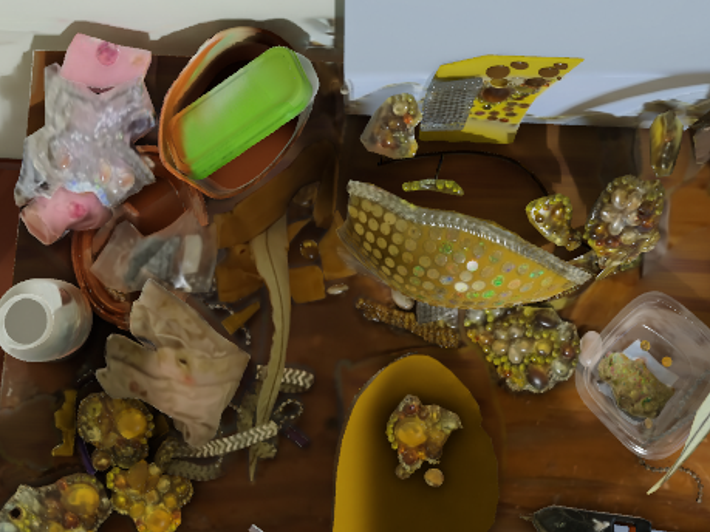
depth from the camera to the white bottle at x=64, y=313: 101.1 centimetres
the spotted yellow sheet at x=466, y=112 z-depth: 101.8 centimetres
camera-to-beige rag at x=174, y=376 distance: 106.6 centimetres
